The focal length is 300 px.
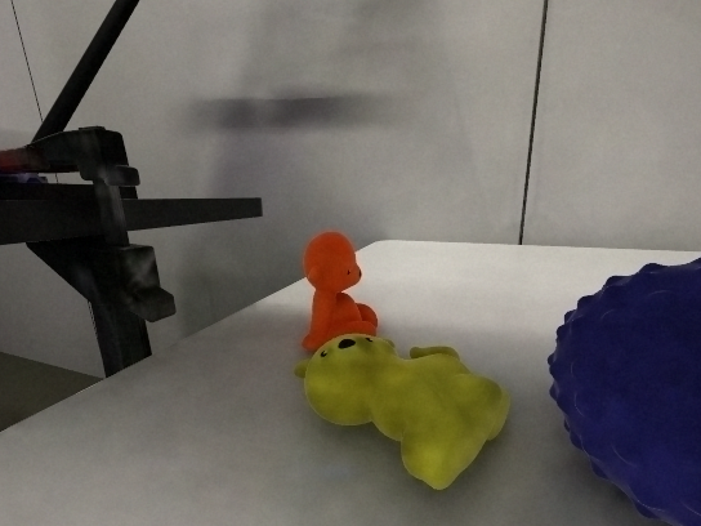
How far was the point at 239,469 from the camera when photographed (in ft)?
0.391

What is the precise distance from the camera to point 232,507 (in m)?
0.105

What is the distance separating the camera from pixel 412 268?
432mm

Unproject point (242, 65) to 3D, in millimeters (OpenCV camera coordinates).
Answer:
(-262, -490, 771)

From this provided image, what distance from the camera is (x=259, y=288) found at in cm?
90.6

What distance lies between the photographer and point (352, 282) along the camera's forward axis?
0.218 meters

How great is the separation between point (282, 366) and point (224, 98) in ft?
2.757

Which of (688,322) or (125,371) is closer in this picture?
(688,322)

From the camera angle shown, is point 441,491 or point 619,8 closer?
point 441,491

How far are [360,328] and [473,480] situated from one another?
11.1 centimetres

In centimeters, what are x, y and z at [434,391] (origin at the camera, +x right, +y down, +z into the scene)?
(3.3, 4.9, 11.1)

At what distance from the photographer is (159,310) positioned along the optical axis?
0.761 ft

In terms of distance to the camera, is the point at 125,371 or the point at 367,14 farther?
the point at 367,14

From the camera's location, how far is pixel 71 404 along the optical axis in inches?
6.49

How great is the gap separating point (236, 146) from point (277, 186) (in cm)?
15.9

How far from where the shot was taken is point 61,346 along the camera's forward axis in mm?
1383

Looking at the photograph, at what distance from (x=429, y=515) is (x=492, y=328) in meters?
0.165
